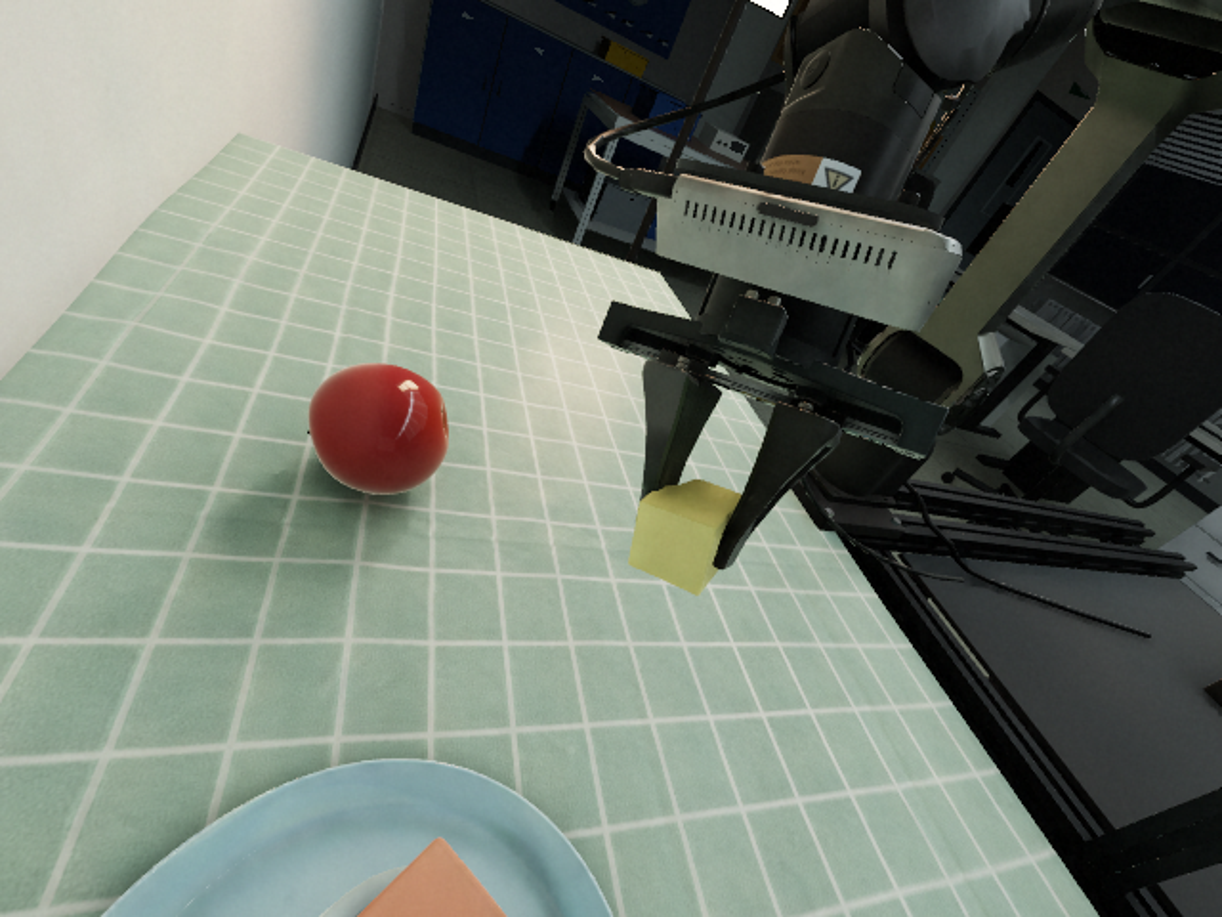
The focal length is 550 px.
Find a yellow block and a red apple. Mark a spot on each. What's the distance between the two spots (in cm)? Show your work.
Yellow block: pixel (669, 543), depth ≈ 22.5 cm
Red apple: pixel (398, 423), depth ≈ 30.2 cm
Offset in the image plane ≈ 15.1 cm
Depth offset = 30.2 - 22.5 = 7.7 cm
Distance = √(offset in the image plane² + depth offset²) = √(15.1² + 7.7²) = 16.9 cm
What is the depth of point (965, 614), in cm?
55.4
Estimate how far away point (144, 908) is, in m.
0.168
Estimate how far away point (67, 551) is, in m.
0.251
